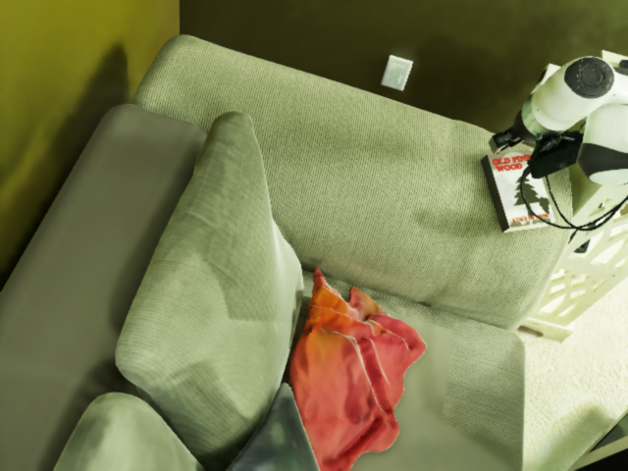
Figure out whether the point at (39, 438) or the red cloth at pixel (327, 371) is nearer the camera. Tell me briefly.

The point at (39, 438).

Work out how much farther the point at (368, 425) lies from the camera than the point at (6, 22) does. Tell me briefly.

The gap is 31.8 cm.

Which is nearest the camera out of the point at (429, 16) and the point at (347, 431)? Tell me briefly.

The point at (347, 431) sits closer.

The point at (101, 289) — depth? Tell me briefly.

107.4 cm from the camera.

